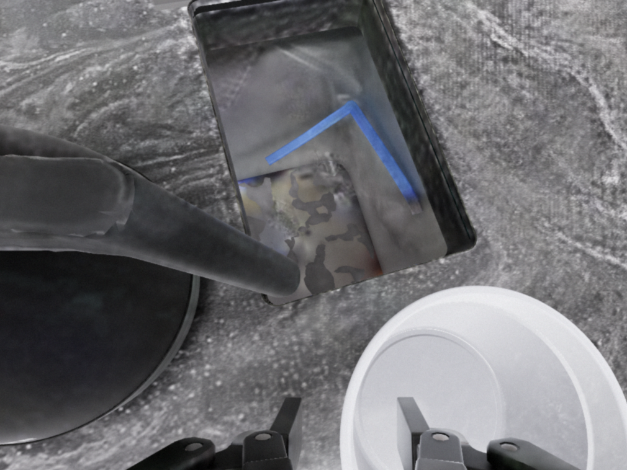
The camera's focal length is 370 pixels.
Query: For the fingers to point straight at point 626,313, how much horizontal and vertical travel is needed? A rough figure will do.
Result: 18 cm to the right, then 4 cm up
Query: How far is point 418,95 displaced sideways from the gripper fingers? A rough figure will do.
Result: 5 cm to the right
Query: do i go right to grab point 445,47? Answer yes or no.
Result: yes
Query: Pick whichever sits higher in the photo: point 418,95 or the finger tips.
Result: point 418,95
